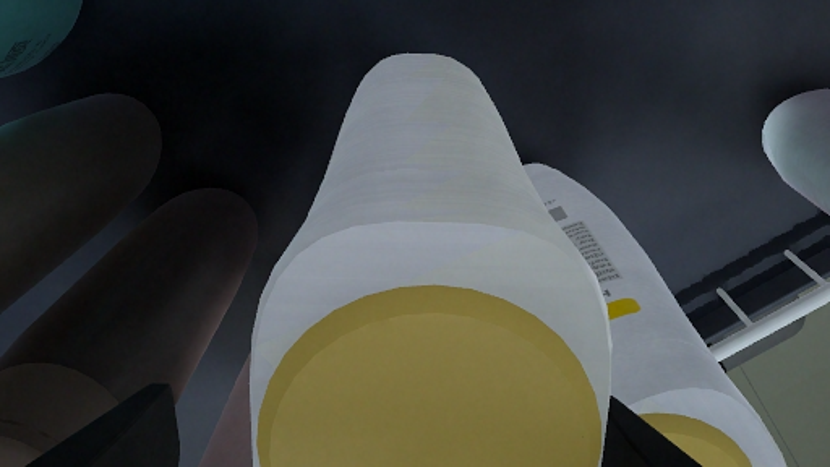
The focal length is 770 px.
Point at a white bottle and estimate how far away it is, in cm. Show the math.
Location: (423, 200)
Opposite edges: (279, 260), (585, 260)
Size in pixels = 585 − 279 = 306 px
Actual size ≈ 3.5 cm
Depth = focal length × actual size / size in pixels = 770 × 3.5 / 306 = 8.8 cm
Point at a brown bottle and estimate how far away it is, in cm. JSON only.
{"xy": [130, 326], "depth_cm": 18.5}
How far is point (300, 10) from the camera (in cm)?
28.5
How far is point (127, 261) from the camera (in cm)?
21.8
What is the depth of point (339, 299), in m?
0.09
